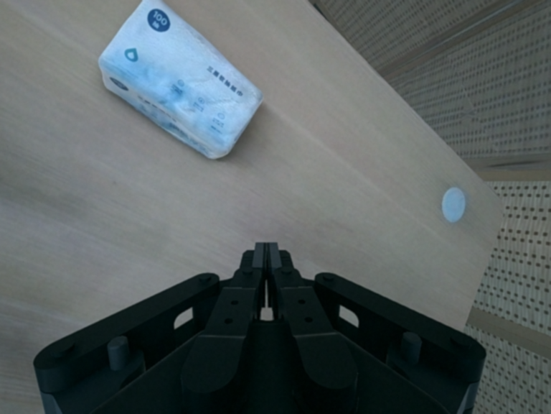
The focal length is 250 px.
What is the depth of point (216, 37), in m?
0.334
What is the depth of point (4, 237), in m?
0.262
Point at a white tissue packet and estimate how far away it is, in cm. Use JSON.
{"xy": [171, 75], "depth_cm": 24.9}
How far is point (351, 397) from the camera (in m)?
0.052
